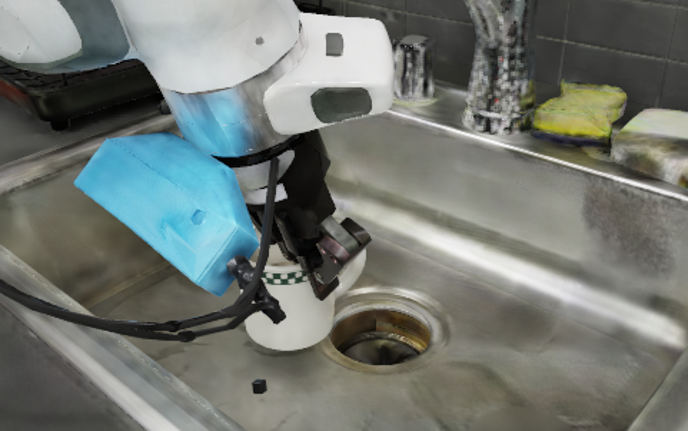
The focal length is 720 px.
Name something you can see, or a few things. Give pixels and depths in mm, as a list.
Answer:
- whitish block (652, 152): 564 mm
- yellow sponge (572, 120): 614 mm

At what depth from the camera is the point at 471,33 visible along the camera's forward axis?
793mm

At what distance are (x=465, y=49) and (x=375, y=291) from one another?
303mm

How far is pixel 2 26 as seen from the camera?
35.4 centimetres

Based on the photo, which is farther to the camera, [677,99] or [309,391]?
[677,99]

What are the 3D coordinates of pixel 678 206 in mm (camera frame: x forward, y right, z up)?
(548, 246, 7)

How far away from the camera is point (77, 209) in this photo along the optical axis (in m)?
0.63

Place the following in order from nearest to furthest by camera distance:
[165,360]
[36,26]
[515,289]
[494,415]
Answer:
[36,26]
[494,415]
[165,360]
[515,289]

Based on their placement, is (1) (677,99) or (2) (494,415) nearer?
(2) (494,415)

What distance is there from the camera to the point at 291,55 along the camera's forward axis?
1.233ft

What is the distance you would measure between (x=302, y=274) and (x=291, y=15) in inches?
8.39

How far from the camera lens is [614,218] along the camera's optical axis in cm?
58.7

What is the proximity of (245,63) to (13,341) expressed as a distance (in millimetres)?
212

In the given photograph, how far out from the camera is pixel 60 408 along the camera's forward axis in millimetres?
365

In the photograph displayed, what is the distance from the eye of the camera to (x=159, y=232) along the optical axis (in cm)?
37.6

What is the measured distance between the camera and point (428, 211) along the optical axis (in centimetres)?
71.8

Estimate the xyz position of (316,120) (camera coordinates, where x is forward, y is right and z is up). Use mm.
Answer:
(391, -15, 51)

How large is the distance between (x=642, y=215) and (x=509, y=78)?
0.15m
